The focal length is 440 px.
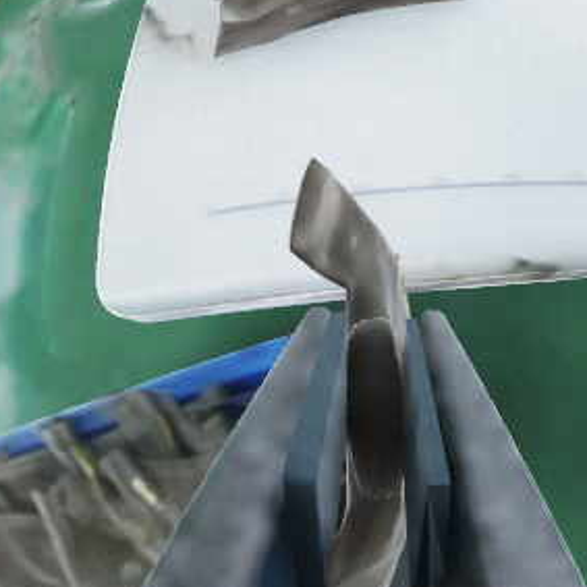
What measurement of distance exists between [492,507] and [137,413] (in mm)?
286

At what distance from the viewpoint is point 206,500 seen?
0.105ft

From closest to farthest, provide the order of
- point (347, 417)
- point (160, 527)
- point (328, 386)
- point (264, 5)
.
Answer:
point (328, 386), point (347, 417), point (264, 5), point (160, 527)

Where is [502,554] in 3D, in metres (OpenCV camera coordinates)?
(0.014, 0.018, 0.024)

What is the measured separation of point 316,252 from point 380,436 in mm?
38

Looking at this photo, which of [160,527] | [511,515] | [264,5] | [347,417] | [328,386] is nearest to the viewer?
[511,515]

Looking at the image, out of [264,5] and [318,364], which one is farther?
[264,5]

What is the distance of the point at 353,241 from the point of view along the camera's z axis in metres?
0.100

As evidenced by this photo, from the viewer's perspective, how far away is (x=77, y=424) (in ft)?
1.009

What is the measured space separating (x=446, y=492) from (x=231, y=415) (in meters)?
0.301

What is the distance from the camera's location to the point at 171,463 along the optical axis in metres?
0.306

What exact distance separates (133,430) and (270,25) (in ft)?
1.044

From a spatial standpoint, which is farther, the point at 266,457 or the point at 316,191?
the point at 316,191

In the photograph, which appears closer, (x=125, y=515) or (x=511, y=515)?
(x=511, y=515)

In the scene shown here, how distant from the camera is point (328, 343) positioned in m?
0.063

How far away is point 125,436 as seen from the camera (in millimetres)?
287

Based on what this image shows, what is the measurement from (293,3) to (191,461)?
1.133 feet

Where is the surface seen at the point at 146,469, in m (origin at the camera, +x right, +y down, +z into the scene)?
(-0.113, 0.126, 0.299)

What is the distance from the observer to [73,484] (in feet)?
0.947

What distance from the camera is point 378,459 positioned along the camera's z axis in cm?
6.7

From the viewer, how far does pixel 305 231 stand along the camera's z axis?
8.6cm

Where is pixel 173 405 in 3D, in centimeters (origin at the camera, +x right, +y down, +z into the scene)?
(-8.5, 7.5, 29.2)

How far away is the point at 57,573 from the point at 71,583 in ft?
0.051
